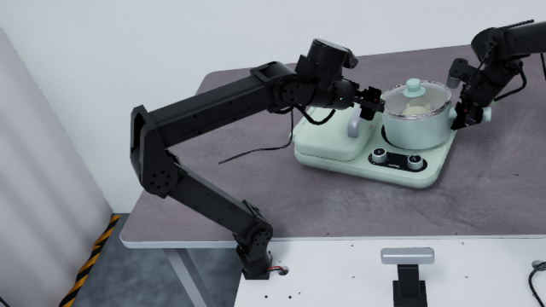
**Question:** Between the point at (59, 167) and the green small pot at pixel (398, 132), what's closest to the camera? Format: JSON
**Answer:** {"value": "green small pot at pixel (398, 132)"}

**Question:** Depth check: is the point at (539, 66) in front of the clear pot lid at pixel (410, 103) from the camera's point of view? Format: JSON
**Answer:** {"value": false}

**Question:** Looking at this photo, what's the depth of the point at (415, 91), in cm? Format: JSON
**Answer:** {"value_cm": 107.4}

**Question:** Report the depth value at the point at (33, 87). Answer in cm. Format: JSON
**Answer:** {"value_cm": 192.9}

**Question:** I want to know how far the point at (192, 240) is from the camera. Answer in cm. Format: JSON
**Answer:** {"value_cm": 112.3}

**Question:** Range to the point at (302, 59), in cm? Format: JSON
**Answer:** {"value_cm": 82.0}

